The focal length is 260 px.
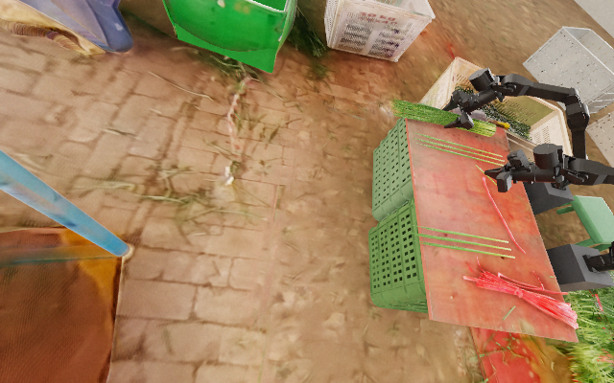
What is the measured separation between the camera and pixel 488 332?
113.6 centimetres

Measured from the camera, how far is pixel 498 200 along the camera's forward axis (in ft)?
3.31

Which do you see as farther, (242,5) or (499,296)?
(242,5)

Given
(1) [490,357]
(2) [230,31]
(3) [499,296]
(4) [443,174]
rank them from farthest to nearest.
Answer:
(2) [230,31] → (1) [490,357] → (4) [443,174] → (3) [499,296]

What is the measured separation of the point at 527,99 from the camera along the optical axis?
151.9 cm

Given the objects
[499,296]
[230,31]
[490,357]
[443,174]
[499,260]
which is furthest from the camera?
[230,31]

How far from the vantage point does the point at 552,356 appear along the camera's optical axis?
1147mm

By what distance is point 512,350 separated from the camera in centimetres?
112.6

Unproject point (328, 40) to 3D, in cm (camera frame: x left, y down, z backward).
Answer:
(-15.2, -106.7, -182.8)

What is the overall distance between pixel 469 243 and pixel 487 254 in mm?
73

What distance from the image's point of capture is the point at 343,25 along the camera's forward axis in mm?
1696

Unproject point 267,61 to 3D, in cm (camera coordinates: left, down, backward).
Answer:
(23.1, -75.5, -150.3)

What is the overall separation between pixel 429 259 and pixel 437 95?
3.563 ft

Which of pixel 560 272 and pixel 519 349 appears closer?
pixel 560 272

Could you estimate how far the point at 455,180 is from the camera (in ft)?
3.29

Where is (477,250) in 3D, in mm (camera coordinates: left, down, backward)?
(-571, 198, -868)

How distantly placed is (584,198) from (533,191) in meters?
0.51

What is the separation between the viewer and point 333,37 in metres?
1.78

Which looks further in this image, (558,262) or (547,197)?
(547,197)

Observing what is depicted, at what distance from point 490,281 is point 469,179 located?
401mm

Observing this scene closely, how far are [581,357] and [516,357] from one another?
235 millimetres

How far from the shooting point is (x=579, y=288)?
1.02m

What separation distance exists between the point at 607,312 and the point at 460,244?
0.92 meters
